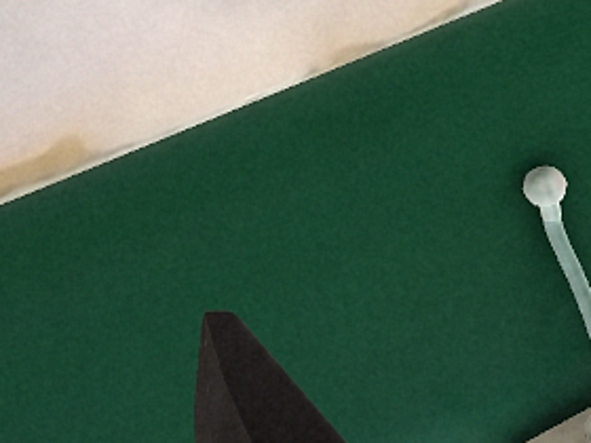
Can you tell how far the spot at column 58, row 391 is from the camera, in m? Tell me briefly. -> 0.396 m or so.
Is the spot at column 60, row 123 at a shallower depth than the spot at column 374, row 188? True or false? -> true
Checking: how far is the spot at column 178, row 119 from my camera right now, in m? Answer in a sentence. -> I'd estimate 0.328 m.
